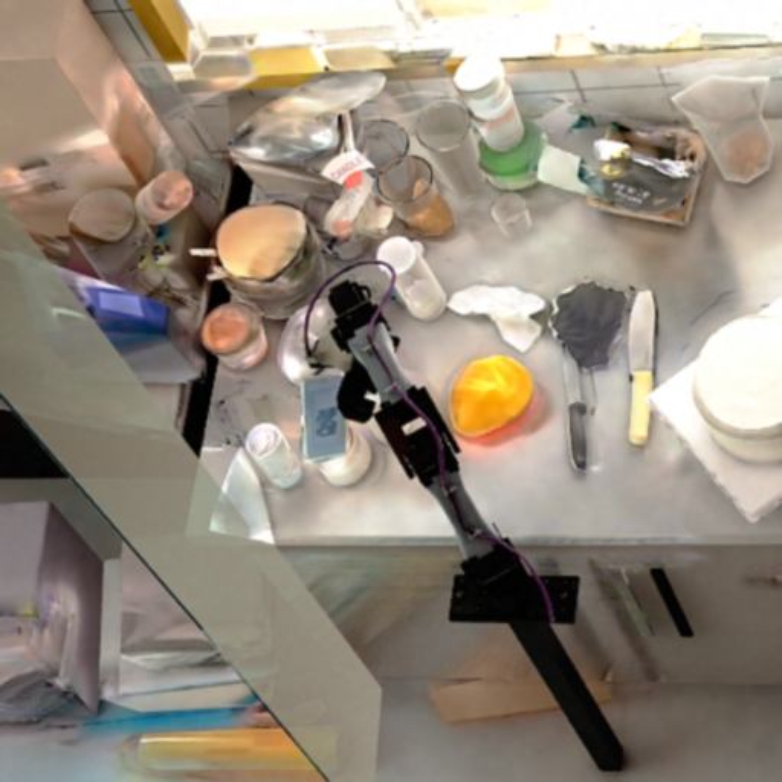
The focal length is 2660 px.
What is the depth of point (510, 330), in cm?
456.9
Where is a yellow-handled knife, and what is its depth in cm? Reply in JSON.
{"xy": [640, 367], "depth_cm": 446.8}
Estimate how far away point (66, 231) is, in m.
5.01
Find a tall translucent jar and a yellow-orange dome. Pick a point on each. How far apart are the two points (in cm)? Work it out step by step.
Tall translucent jar: pixel (414, 281), depth ≈ 454.3 cm
Yellow-orange dome: pixel (503, 384), depth ≈ 447.3 cm
Gap in the image plane ≈ 22.9 cm
Depth gap = 454.3 - 447.3 = 7.0 cm
Straight-line distance = √(gap in the image plane² + depth gap²) = √(22.9² + 7.0²) = 23.9 cm
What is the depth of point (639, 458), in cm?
439.4
